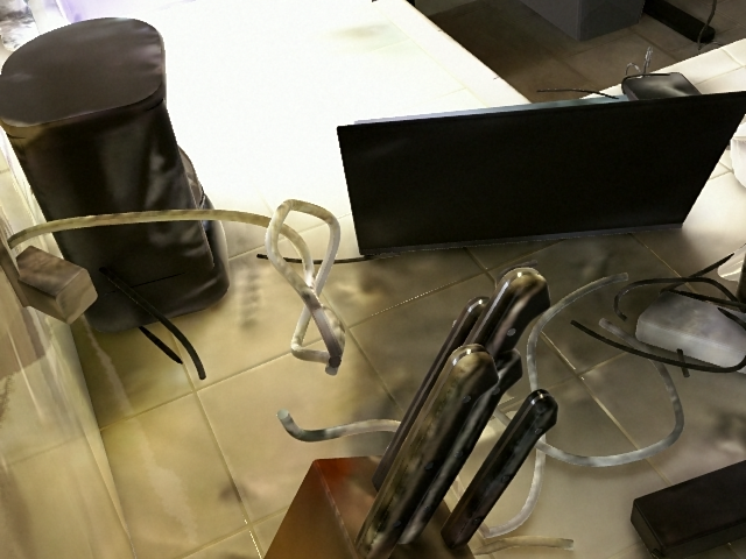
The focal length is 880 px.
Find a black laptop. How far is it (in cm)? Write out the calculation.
Pixel: (667, 140)
Opposite edges: (347, 187), (721, 155)
Span in the image = sqrt((721 - 347)**2 + (187 - 155)**2) = 375 px
True span ~ 32.6 cm
Depth = focal length * true span / span in the image = 880 * 32.6 / 375 = 76.5 cm
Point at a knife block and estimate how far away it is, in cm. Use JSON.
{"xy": [393, 509], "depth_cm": 43.1}
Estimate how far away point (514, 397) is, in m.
0.756
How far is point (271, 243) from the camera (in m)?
0.495
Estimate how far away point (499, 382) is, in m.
0.424
